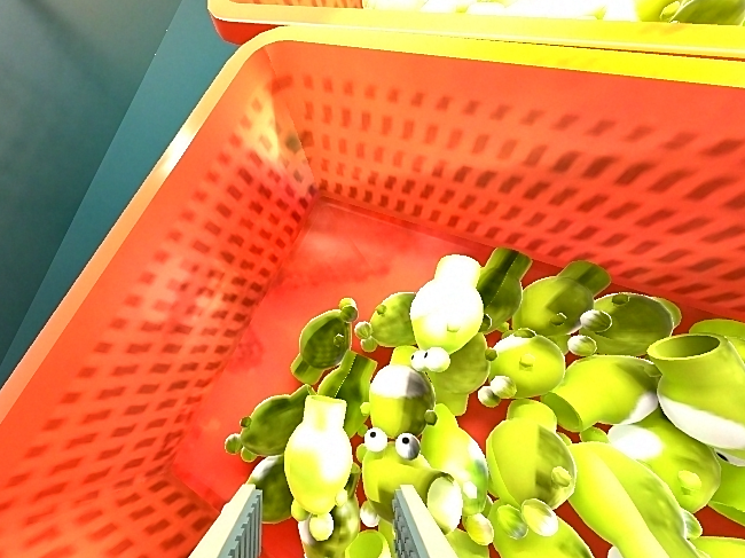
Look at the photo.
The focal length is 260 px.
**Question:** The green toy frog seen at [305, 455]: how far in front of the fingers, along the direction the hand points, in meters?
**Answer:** 0.025 meters along the approach axis.

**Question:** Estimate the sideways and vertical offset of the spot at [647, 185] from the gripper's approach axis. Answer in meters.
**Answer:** To line the gripper up with the spot at [647, 185] in its own frame, it should move 0.131 meters right and 0.122 meters up.

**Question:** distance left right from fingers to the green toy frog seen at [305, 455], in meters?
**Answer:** 0.010 meters left to line up with the green toy frog seen at [305, 455].

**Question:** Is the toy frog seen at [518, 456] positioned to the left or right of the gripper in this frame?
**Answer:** It's right for the toy frog seen at [518, 456].

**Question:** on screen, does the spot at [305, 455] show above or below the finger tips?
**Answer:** In the frame, the spot at [305, 455] is above the finger tips.

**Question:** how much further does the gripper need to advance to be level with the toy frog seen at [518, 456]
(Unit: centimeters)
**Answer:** 1.9 centimeters from the fingertips.

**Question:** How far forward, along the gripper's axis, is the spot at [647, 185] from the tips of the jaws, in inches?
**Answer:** 0.4 inches from the fingertips.

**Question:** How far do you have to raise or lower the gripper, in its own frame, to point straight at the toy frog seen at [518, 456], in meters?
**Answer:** In the gripper's own frame, the vertical correction needed to align with the toy frog seen at [518, 456] is 0.011 meters up.

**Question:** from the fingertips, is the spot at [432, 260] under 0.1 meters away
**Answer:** no

